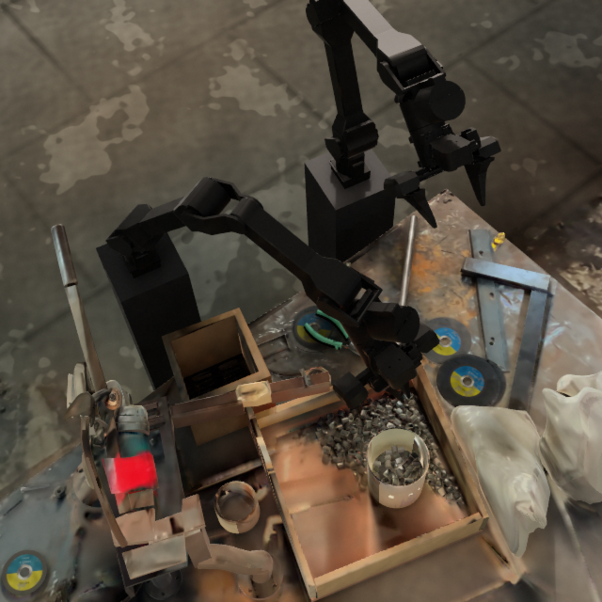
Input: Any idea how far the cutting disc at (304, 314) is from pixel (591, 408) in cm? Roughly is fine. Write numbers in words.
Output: Fifty-four centimetres
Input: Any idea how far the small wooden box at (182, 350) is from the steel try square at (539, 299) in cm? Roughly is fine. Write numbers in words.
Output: Sixty-six centimetres
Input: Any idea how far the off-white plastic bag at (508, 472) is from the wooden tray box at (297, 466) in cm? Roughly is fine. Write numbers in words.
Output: Thirty-five centimetres
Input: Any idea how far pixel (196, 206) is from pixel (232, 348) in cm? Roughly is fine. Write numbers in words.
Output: Thirty-two centimetres
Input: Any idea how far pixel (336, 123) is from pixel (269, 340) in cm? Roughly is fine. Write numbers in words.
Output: Forty-three centimetres
